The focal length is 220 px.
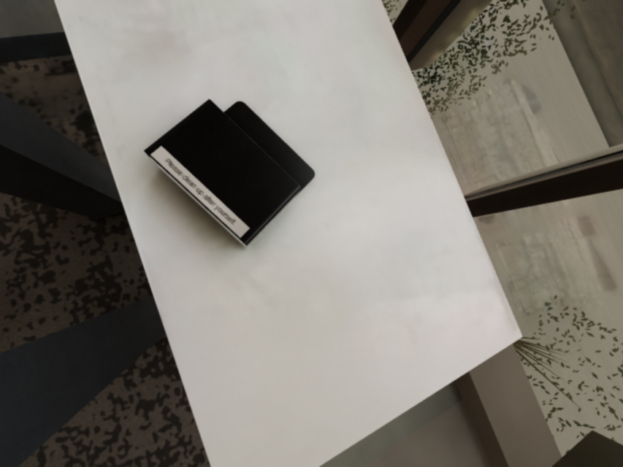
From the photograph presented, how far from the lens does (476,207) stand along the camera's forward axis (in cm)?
92.0

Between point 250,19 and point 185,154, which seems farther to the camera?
point 250,19

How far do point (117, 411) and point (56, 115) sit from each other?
1.182 meters

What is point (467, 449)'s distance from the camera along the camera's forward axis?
1.165 metres

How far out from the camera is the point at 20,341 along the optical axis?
2.206ft

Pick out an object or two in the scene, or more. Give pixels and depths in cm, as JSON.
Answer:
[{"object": "black holder", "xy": [243, 179], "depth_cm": 20.2}]

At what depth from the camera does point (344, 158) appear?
0.282 meters

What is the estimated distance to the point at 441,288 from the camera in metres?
0.301

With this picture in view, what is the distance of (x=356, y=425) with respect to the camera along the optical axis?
0.810ft

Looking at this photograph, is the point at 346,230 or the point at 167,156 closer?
the point at 167,156

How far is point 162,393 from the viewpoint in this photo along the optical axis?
791 millimetres

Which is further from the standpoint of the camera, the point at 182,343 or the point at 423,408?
the point at 423,408

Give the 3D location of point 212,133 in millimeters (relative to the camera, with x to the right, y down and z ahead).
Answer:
(-95, -94, 198)

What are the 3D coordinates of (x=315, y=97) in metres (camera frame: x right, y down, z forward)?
(0.000, -0.171, 0.281)

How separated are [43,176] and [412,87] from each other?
79.5 cm

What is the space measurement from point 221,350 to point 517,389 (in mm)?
1523

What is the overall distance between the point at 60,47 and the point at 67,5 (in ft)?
3.150

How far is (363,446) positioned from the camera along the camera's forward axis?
1.011m
